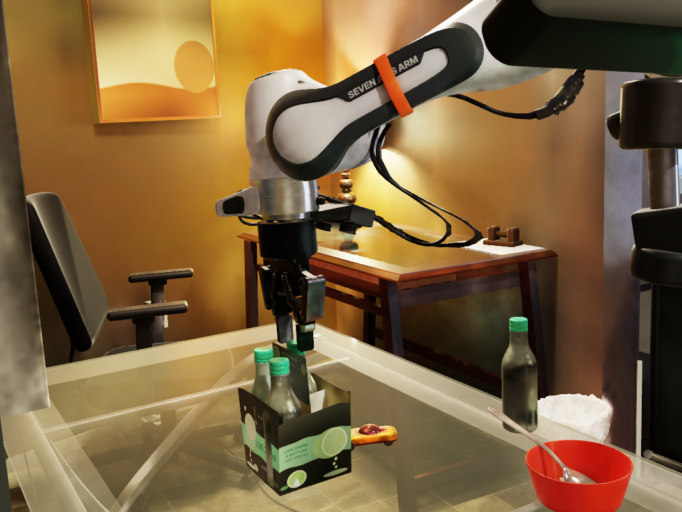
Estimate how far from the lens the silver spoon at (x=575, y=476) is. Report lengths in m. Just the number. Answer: 0.945
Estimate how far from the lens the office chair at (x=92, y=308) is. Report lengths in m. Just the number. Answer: 2.572
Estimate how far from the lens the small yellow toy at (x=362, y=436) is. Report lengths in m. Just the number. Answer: 1.092
